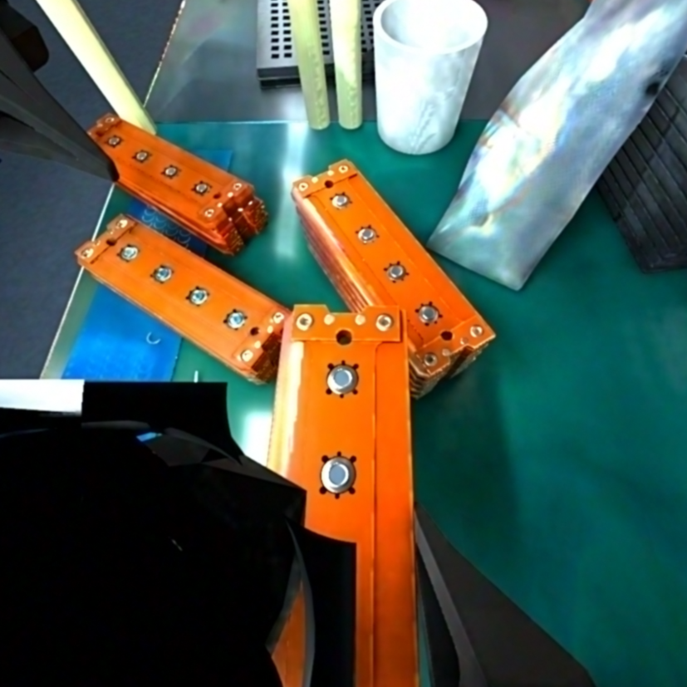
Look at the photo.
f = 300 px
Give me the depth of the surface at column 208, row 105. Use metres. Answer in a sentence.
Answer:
From where the picture was taken, the surface at column 208, row 105 is about 0.438 m away.
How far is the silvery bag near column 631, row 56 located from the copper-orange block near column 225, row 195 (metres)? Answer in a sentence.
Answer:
The copper-orange block near column 225, row 195 lies at a distance from the silvery bag near column 631, row 56 of about 0.357 m.
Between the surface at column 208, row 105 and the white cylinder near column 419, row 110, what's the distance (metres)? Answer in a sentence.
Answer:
The distance of the surface at column 208, row 105 from the white cylinder near column 419, row 110 is about 0.287 m.
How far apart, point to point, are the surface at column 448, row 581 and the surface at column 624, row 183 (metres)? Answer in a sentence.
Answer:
The surface at column 624, row 183 lies at a distance from the surface at column 448, row 581 of about 0.418 m.
